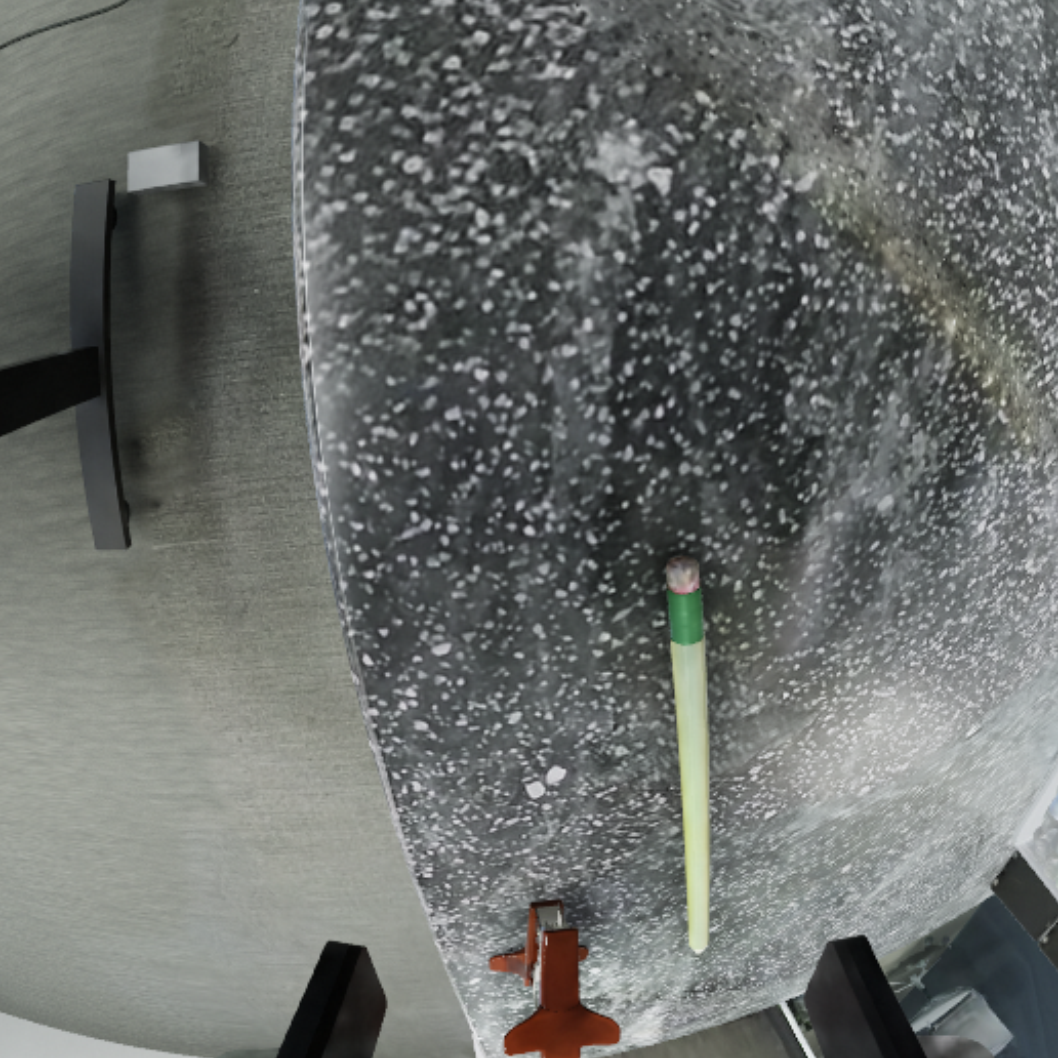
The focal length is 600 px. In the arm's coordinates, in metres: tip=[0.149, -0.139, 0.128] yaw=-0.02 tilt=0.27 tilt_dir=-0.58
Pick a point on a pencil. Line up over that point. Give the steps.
Pencil: pixel (696, 825)
Spot straight below the gripper: (543, 761)
Error right in the image ~ 0.042 m
Error up in the image ~ -0.030 m
Image right, in the arm's axes = (cos(yaw), sin(yaw)) = (cos(-0.02), sin(-0.02)) = (1.000, -0.020)
Image up, in the arm's axes = (-sin(yaw), cos(yaw)) = (0.020, 1.000)
Move = error right * image right + error up * image up = 0.042 * (1.000, -0.020) + (-0.030) * (0.020, 1.000) = (0.041, -0.031) m
New position = tip + move = (0.149, -0.139) + (0.041, -0.031) = (0.190, -0.170) m
Distance to move = sqrt(0.041**2 + (-0.031)**2) = 0.051 m
Lined up before the move (within 0.02 m)? 0.051 >= 0.02, so no
